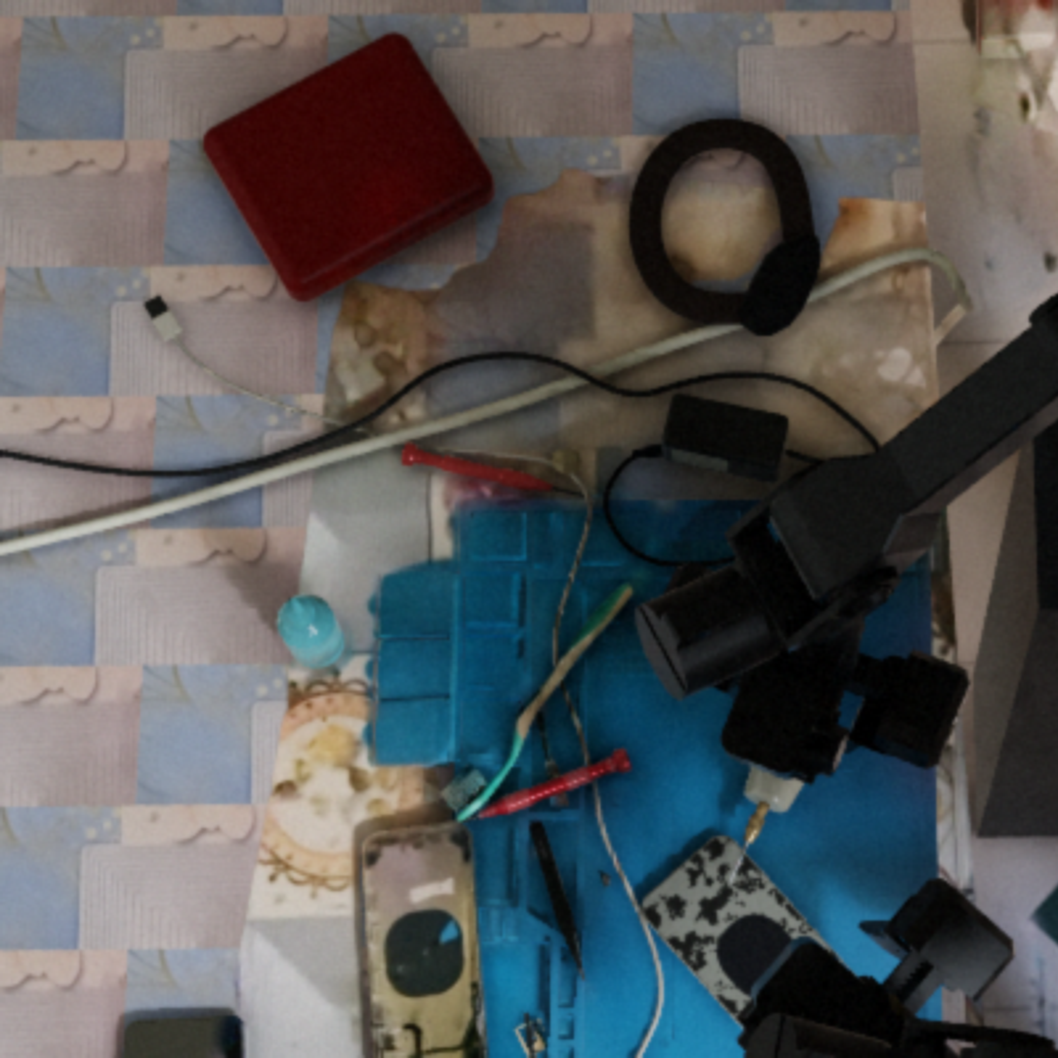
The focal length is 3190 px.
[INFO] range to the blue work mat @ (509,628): 197 centimeters
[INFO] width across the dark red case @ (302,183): 15 centimeters
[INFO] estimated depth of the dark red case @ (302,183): 202 centimeters
